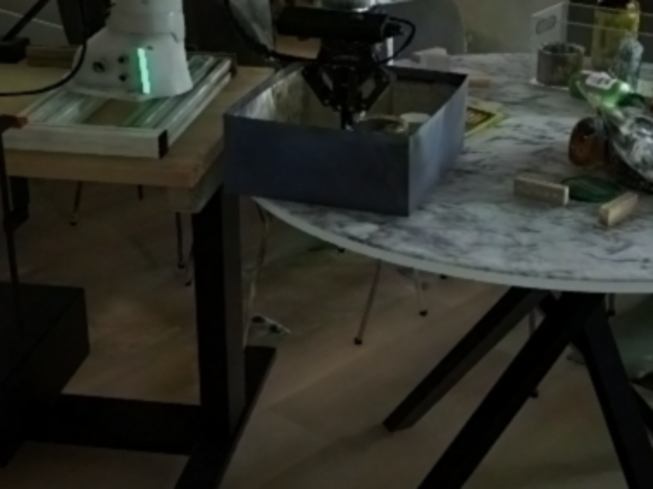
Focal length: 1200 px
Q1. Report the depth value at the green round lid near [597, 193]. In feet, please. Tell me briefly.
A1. Estimated at 5.4 ft.

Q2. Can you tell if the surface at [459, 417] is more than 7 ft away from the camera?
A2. yes

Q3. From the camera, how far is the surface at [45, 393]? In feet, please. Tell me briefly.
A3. Its depth is about 7.8 ft.

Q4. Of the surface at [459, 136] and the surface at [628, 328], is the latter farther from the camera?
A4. yes

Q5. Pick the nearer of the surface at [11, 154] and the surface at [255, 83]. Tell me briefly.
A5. I'd say the surface at [11, 154].

